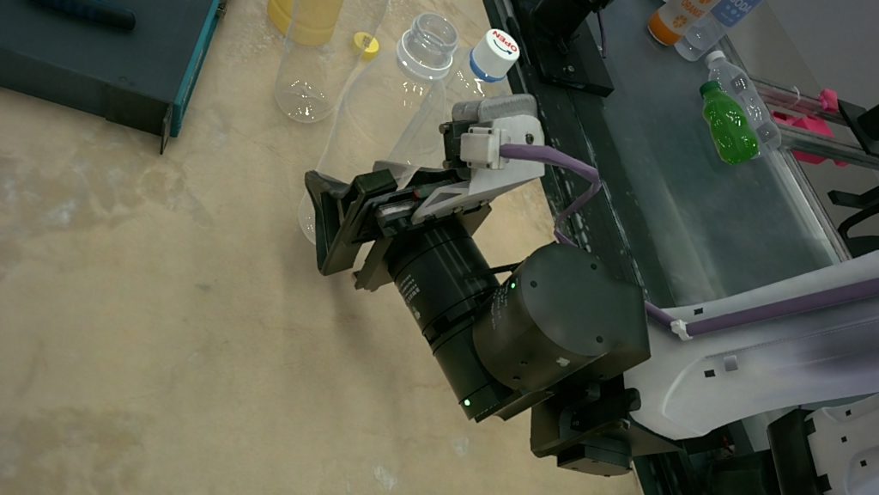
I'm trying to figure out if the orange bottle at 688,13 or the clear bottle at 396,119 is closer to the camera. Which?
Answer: The clear bottle
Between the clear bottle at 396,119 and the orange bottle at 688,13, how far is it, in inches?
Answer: ~31.6 in
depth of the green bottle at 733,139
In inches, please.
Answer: ~32.6 in
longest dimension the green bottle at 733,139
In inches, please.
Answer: ~5.3 in
